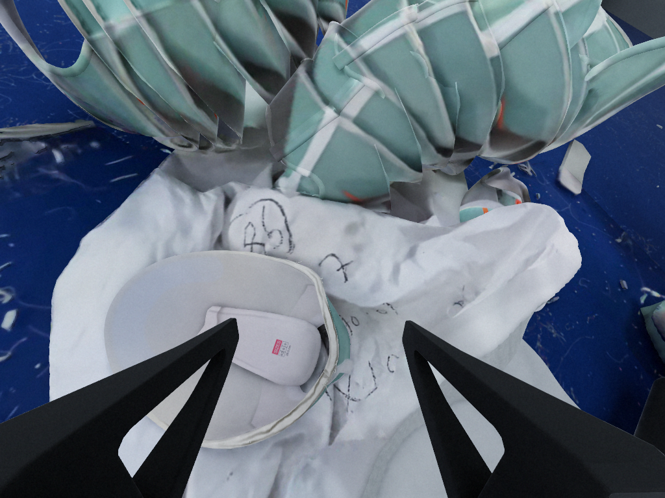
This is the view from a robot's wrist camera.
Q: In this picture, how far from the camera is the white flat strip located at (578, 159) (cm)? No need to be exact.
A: 68 cm from the camera.
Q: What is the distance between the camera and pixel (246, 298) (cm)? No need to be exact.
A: 29 cm from the camera.
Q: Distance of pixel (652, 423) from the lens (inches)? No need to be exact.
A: Roughly 12 in from the viewpoint.
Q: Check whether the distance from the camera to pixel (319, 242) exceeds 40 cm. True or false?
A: false
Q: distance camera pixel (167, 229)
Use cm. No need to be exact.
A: The camera is 31 cm from pixel (167, 229).
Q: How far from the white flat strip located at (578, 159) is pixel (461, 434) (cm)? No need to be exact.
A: My estimate is 103 cm.
